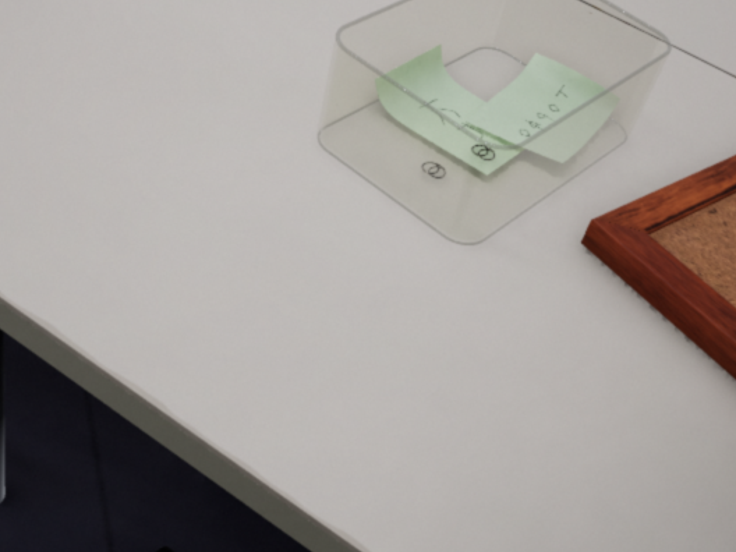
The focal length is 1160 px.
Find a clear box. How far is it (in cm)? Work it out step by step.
Pixel: (623, 56)
Edge pixels: (355, 19), (598, 161)
Span in pixels = √((598 − 355)² + (161 − 19)²) = 281 px
Physical span ≈ 13.5 cm
Depth = focal length × physical span / span in pixels = 1160 × 13.5 / 281 = 55.7 cm
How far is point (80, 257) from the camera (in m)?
0.45
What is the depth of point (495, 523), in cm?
39.8
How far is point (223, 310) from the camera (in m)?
0.45
